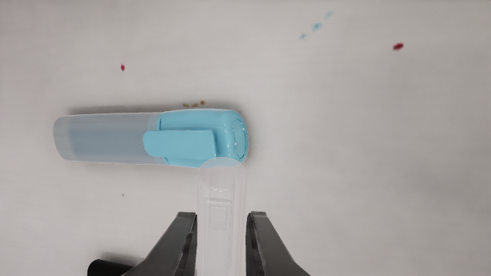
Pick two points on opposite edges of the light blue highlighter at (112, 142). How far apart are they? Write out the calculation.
Actual size ≈ 2.4 cm
Endpoints: (112, 113), (112, 163)
Size in the image = 163 - 113 = 50 px
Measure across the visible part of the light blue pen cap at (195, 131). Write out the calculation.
Actual size ≈ 2.6 cm
Endpoints: (195, 108), (195, 167)
Size in the image = 167 - 108 = 59 px
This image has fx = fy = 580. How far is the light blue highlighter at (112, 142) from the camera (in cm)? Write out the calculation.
Depth = focal length × actual size / size in the image = 580 × 2.4 / 50 = 27.8 cm
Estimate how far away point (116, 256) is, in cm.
32.2
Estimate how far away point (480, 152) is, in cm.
18.9
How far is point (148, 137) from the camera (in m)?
0.25
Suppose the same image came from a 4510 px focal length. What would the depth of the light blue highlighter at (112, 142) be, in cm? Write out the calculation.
Depth = focal length × actual size / size in the image = 4510 × 2.4 / 50 = 216.5 cm
